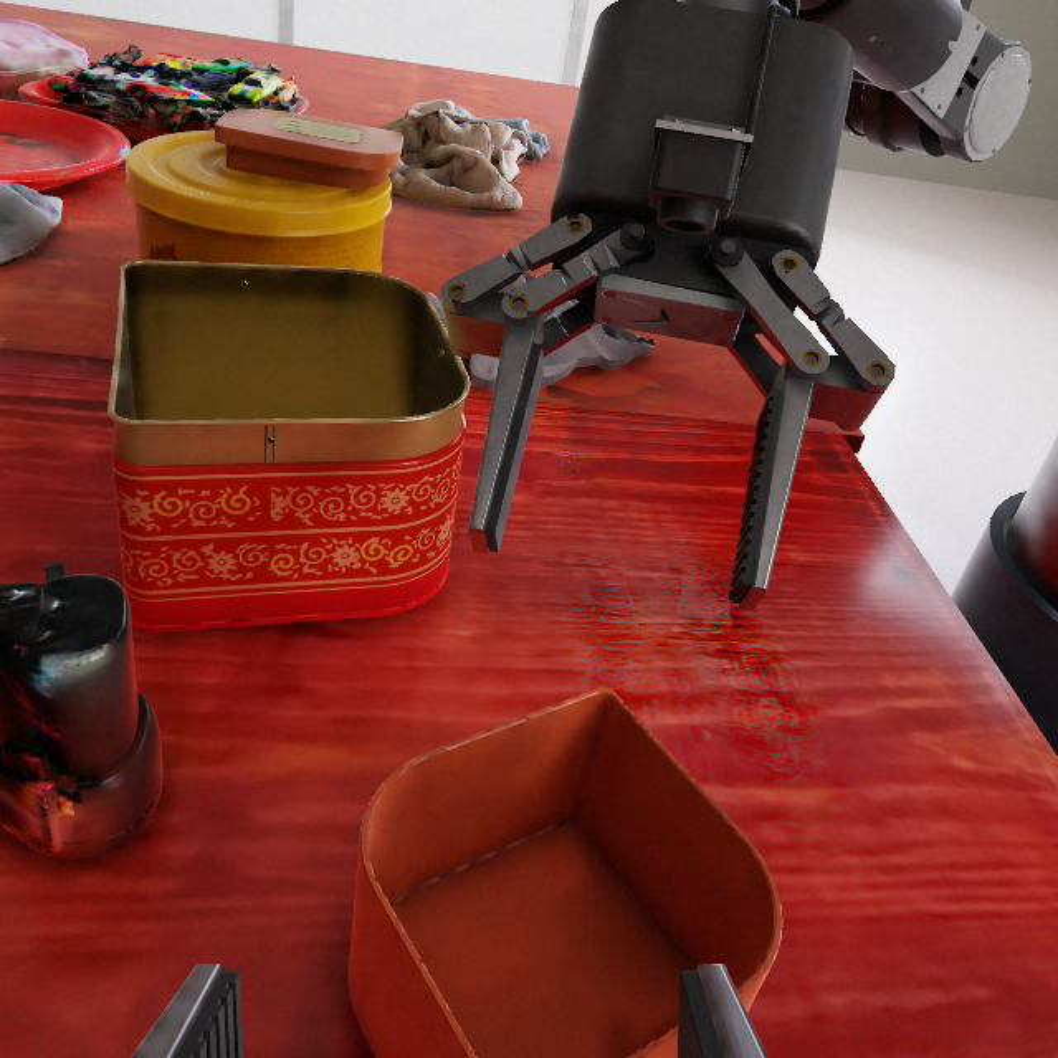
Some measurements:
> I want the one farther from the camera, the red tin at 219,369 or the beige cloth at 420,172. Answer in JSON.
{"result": "beige cloth"}
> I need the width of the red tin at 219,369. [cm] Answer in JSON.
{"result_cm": 12.3}
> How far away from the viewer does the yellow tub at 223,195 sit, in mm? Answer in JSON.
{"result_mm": 498}
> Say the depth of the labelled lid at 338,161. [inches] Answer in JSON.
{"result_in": 20.3}
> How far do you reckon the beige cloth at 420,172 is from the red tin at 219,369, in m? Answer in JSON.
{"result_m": 0.437}
